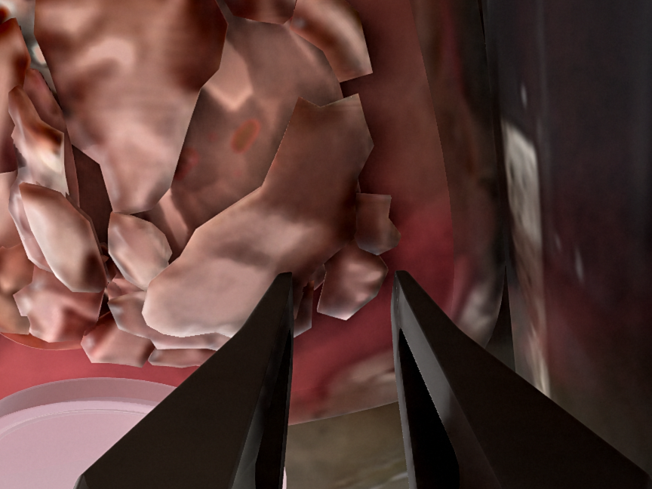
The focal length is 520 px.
Operator: How distant is the surface at 129,463 from the ham strip seen at 61,221? Measure in cm.
Robot: About 7.2 cm
Operator: how far is the surface at 625,330 from the surface at 46,239 in real life
Measure in cm.
Robot: About 11.9 cm
Operator: What's the distance to the ham strip seen at 61,221 from the camera position? Measure in cm.
Robot: About 11.8 cm
Operator: Quick one: depth of the surface at 625,330? Measure in cm.
Robot: About 7.5 cm
